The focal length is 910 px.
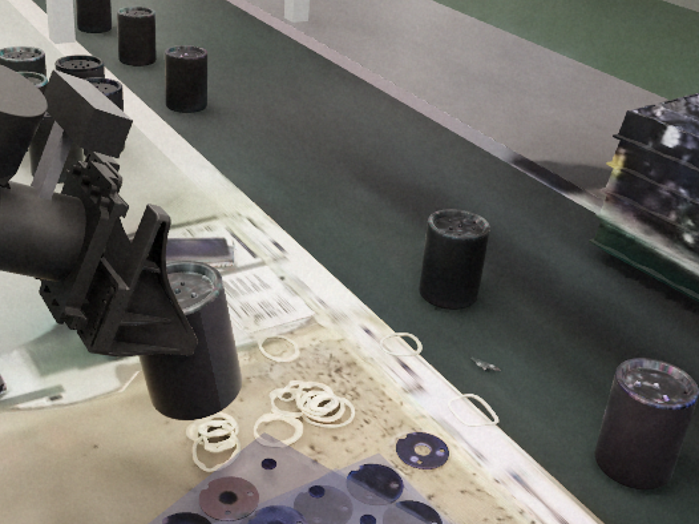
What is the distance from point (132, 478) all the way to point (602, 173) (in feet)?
3.001

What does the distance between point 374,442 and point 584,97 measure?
3.564 ft

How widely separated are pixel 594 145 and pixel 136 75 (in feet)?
2.775

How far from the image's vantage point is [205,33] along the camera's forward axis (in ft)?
6.465

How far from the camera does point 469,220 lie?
3.540 feet

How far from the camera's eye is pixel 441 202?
1328 mm

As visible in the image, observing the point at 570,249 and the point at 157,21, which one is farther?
the point at 157,21

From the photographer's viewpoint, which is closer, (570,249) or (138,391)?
(138,391)

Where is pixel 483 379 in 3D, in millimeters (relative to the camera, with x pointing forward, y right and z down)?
(964, 141, 124)

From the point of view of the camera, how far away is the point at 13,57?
54.41 inches

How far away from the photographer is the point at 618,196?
1.147 m

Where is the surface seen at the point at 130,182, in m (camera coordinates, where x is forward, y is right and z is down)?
(1.249, -0.301, -0.109)

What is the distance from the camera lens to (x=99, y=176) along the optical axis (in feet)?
1.945

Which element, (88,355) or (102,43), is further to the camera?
(102,43)

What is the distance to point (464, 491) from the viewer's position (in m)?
0.781

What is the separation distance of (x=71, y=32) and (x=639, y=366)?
4.379 feet

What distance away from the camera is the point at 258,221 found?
1.180 meters
